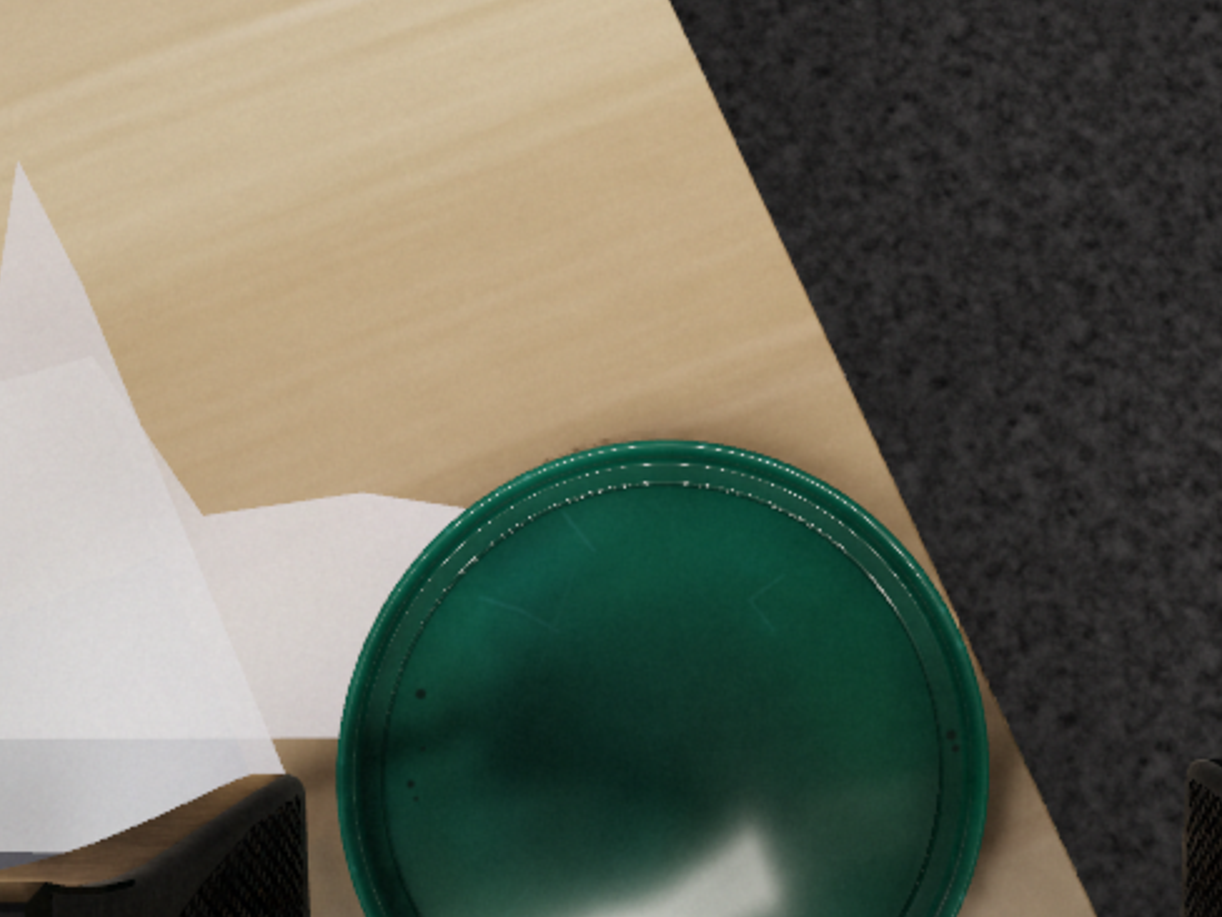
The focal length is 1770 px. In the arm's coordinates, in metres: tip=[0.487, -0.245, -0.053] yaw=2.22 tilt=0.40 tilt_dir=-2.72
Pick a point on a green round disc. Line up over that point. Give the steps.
Green round disc: at (702, 737)
Going straight down, the gripper lands at: (722, 855)
Error right in the picture ≈ -0.004 m
Error up in the picture ≈ 0.015 m
Picture right, in the arm's axes = (cos(yaw), sin(yaw)) = (cos(2.22), sin(2.22)) = (-0.605, 0.797)
Picture up, in the arm's axes = (-sin(yaw), cos(yaw)) = (-0.797, -0.605)
Move = error right × picture right + error up × picture up = -0.004 × (-0.605, 0.797) + 0.015 × (-0.797, -0.605) = (-0.010, -0.012) m
Target = tip + move = (0.487, -0.245) + (-0.010, -0.012) = (0.477, -0.257) m
Distance to move = √((-0.010)² + (-0.012)²) = 0.016 m
Already lined up (within 0.02 m)? 0.016 < 0.02, so yes
